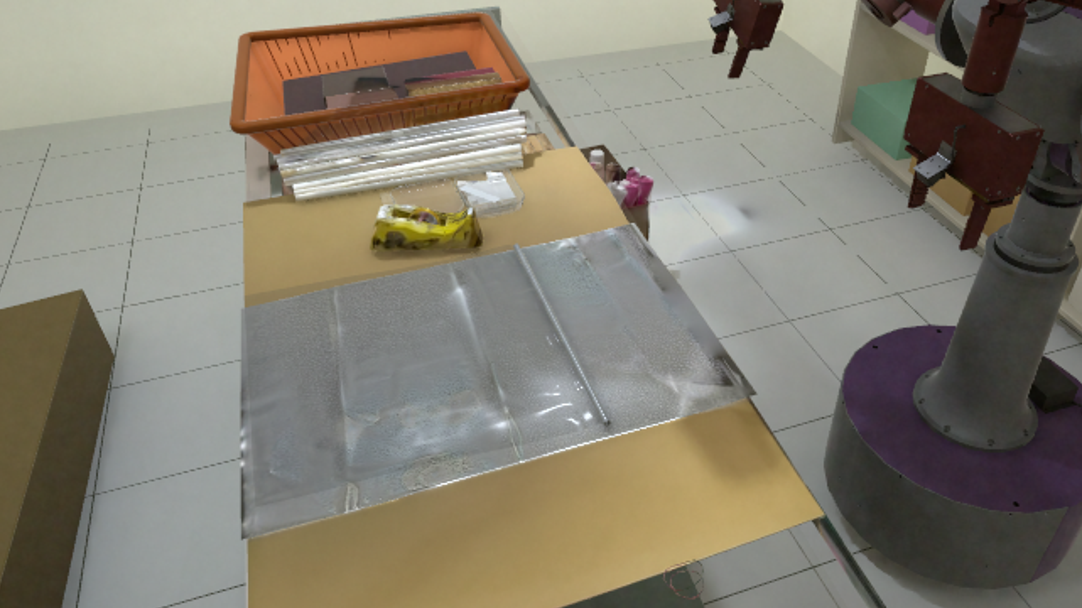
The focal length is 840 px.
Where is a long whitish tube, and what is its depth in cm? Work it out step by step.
Position in the image: (500, 115)
Opposite edges: (280, 153), (519, 111)
Apparent size = √((519 − 280)² + (153 − 111)²) = 243 px
Physical size ≈ 44.0 cm
Distance = focal length × physical size ÷ apparent size = 840 × 44.0 ÷ 243 = 152.1 cm
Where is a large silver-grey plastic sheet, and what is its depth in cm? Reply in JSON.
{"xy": [613, 271], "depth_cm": 133.2}
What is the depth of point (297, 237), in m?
1.423
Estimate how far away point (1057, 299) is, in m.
1.561
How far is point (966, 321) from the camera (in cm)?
167.5
